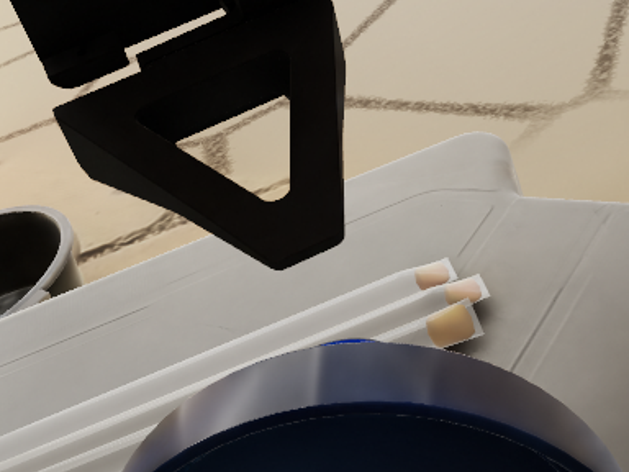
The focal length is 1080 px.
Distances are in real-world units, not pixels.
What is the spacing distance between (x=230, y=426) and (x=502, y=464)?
3.0 cm

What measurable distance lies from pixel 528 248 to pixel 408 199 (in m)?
0.086

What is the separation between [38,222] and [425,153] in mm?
1515

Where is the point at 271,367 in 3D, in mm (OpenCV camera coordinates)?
(-4, 13, 103)

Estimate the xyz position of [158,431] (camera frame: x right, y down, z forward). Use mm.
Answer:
(-15, 19, 106)

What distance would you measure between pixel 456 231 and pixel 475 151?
0.069 meters

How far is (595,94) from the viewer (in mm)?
1909

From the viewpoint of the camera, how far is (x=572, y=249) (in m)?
0.463

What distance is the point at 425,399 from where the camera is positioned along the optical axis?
0.308 feet

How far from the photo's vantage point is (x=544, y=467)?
0.352 ft

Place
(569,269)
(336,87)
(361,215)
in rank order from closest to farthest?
(336,87) < (569,269) < (361,215)

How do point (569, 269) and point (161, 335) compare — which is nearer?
point (569, 269)

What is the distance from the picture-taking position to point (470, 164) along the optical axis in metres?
0.549

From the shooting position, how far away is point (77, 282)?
1.869m

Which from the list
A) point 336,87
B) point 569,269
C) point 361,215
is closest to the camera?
point 336,87

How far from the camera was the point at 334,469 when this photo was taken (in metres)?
0.108

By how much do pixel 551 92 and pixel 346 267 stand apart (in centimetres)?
153.9

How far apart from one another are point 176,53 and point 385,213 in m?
0.304

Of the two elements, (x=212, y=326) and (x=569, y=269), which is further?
(x=212, y=326)

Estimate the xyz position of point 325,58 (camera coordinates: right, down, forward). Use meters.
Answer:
(0.002, -0.038, 0.232)

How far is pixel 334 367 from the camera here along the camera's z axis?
3.91 inches

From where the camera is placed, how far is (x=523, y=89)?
2.017 metres
